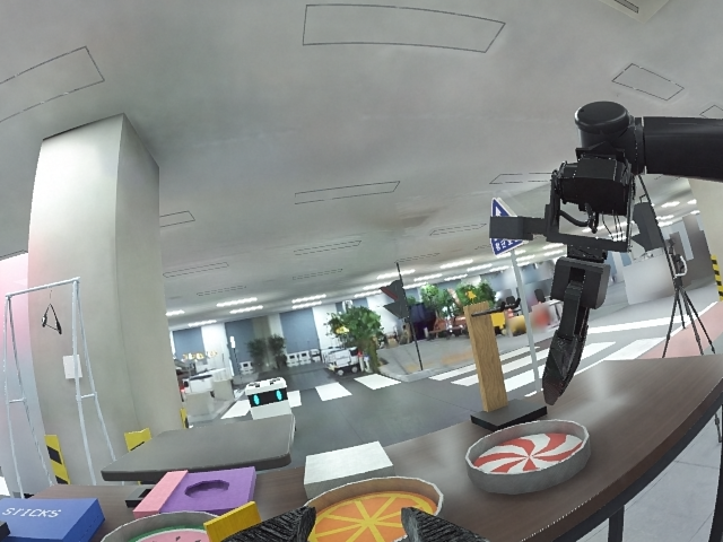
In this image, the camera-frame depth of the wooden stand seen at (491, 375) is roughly 530 mm.
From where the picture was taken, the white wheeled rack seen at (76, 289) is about 1252 mm away.
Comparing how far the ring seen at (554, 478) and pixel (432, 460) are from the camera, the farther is pixel (432, 460).
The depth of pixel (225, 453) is 1149 mm.
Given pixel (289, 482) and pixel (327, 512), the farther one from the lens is pixel (289, 482).
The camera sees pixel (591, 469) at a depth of 257 mm.
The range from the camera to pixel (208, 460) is 1074 mm.
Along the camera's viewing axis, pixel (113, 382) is 1425 mm out.
